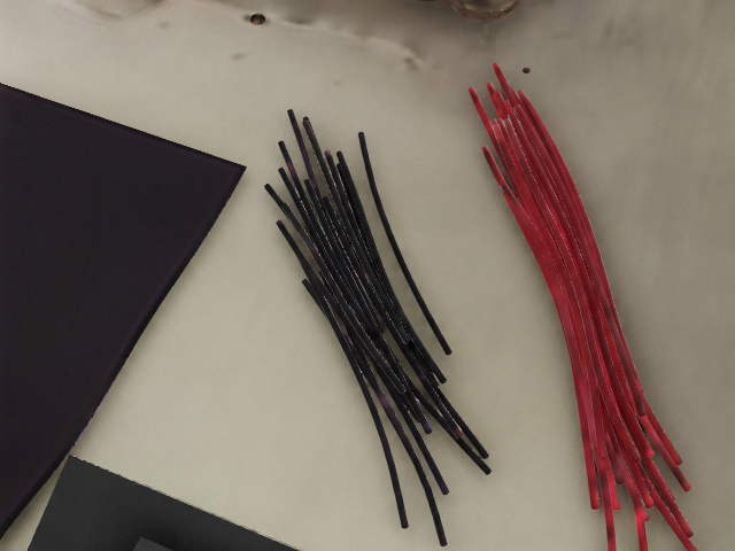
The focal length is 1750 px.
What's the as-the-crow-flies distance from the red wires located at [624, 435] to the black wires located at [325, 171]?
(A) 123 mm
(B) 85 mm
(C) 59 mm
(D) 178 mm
(B)
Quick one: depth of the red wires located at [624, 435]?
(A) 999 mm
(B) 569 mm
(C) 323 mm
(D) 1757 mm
(C)
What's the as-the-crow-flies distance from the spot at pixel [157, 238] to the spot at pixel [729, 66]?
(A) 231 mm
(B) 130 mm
(B)
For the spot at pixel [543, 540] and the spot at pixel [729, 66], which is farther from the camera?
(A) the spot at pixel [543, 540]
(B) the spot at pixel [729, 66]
(B)
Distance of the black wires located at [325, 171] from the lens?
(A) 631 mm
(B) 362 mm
(B)
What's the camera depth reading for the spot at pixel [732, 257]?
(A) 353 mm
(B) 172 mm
(A)
